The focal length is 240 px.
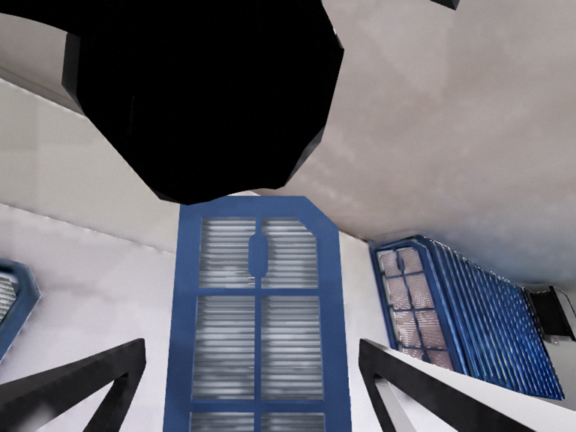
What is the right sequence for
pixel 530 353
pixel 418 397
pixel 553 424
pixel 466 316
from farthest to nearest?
pixel 530 353 → pixel 466 316 → pixel 418 397 → pixel 553 424

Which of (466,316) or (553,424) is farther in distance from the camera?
(466,316)

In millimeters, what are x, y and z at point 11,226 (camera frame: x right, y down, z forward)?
(-226, 9, 168)

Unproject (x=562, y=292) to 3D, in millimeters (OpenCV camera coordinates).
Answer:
(568, 162, 598)

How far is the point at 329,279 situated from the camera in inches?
5.09

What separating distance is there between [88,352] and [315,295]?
0.628ft

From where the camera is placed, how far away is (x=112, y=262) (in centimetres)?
20.3

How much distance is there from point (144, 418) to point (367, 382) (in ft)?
0.625

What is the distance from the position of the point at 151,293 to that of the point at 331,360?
0.583 ft

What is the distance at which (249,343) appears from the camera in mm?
121

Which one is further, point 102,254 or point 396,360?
point 102,254

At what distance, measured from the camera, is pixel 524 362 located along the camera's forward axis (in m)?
0.451

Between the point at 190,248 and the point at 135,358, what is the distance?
53 millimetres

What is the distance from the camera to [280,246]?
134mm

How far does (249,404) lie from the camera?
0.112 meters

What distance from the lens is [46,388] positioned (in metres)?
0.054

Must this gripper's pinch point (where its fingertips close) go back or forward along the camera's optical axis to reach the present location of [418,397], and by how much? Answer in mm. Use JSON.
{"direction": "back", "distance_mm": 33}

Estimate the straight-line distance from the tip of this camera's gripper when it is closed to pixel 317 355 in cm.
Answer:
3.5

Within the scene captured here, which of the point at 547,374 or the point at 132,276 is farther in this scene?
the point at 547,374

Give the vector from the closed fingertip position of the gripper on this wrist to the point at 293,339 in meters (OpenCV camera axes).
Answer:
(0.019, 0.000, 0.014)

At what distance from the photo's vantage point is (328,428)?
4.50 inches

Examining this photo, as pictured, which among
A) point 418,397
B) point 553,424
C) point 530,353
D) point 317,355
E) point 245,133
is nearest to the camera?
point 245,133

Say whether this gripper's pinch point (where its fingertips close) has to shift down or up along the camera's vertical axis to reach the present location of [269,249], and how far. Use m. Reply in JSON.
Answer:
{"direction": "up", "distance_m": 0.044}

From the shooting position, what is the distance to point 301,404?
11.5cm

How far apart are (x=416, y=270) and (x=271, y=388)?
0.348 m

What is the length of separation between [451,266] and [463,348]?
0.402ft

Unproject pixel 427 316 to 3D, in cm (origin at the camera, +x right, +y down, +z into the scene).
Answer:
(19.4, 14.5, 38.2)
